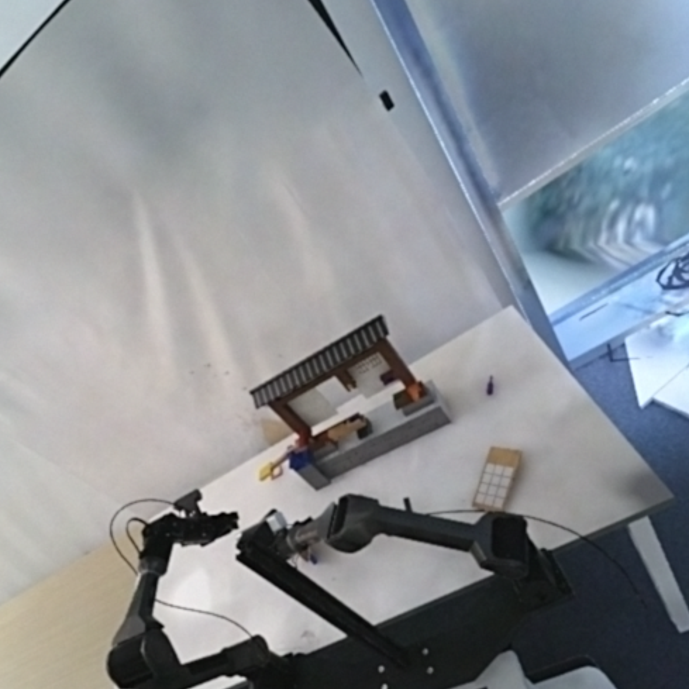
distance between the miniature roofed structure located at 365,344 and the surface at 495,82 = 0.9 m
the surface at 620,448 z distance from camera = 1.0 m
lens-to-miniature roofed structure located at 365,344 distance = 1.2 m
